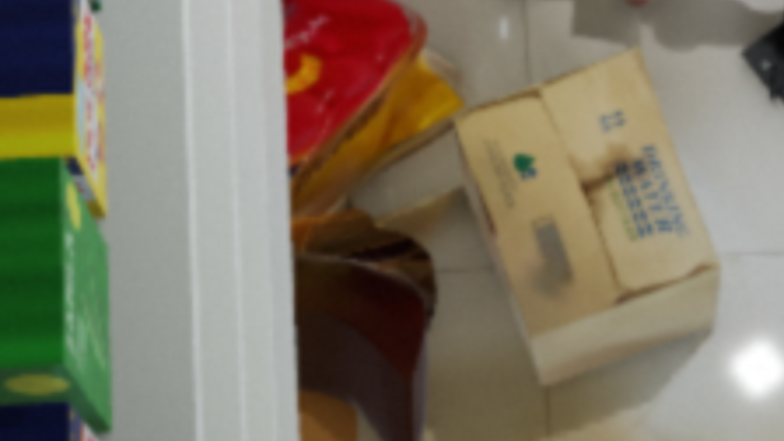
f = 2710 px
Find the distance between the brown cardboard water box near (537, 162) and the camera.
Somewhere near 3.39 m.

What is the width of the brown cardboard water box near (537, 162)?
Just about 0.26 m.

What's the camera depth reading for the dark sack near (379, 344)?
Its depth is about 3.48 m.

